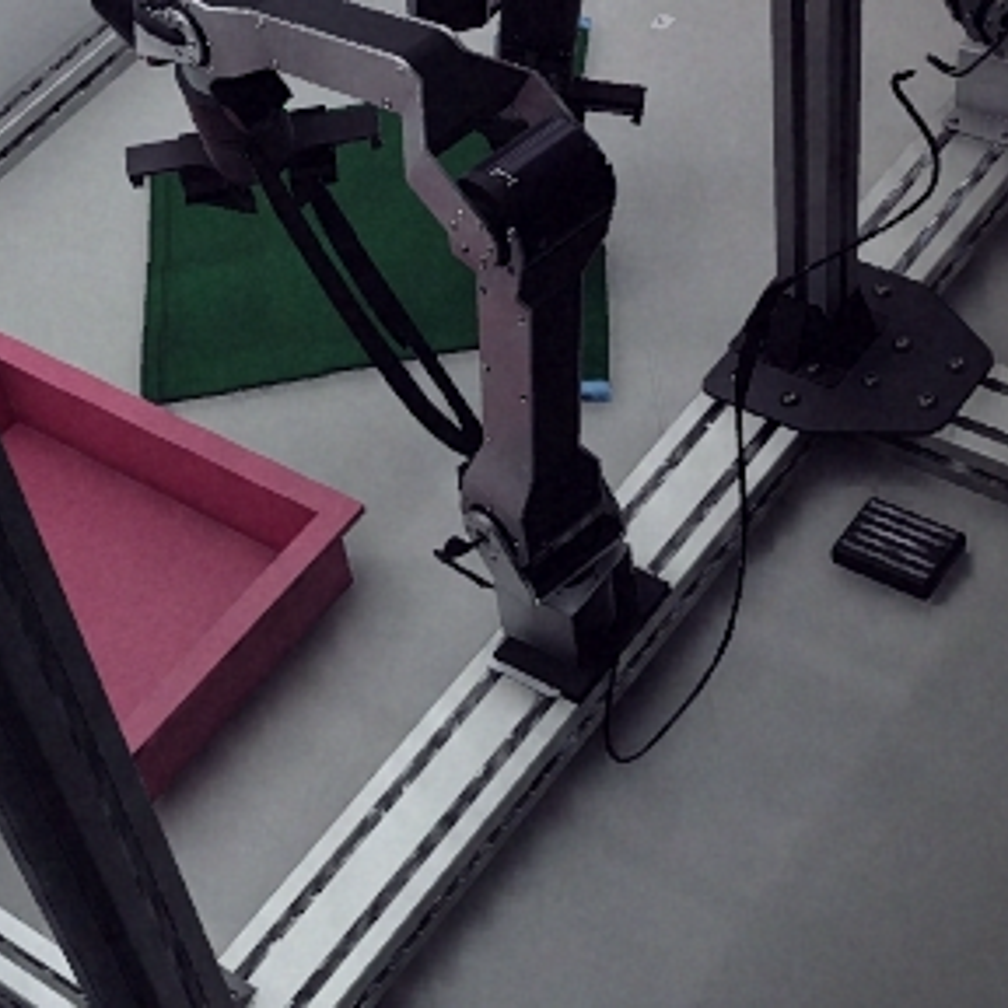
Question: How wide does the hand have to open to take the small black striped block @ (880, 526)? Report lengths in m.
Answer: Close to 0.07 m.

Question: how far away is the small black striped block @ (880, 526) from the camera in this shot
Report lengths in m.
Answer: About 1.36 m from the camera.

